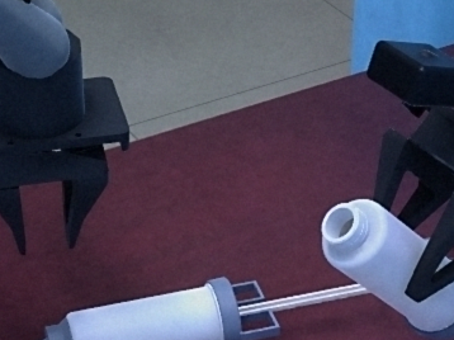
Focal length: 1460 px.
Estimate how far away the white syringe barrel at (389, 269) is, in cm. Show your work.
Real size ≈ 4.3 cm
Opposite edges: (372, 293), (417, 234)
Size in the image = √((417 − 372)² + (293 − 234)²) = 74 px
Depth = focal length × real size ÷ size in the image = 1460 × 4.3 ÷ 74 = 84.8 cm
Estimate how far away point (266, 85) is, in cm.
278.2
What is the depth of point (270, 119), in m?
1.26
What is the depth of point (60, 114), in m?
0.85
